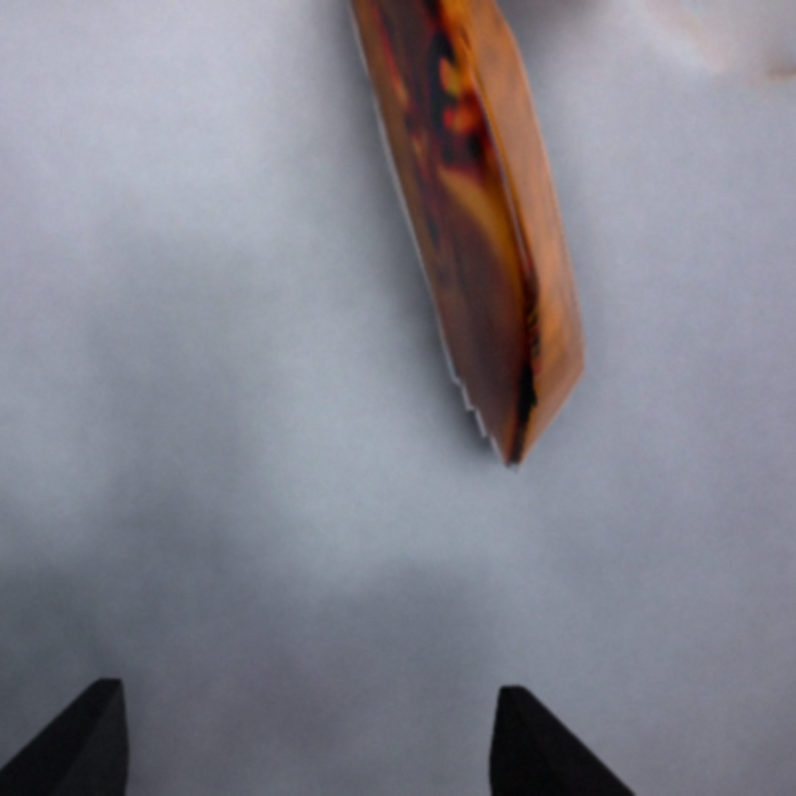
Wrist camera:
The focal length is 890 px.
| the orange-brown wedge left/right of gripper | right |
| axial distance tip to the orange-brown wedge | 1.7 in |
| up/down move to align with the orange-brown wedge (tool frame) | up 1.8 in |
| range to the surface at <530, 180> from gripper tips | 3.1 in |
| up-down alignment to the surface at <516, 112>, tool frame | up 2.6 in |
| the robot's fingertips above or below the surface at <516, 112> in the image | below |
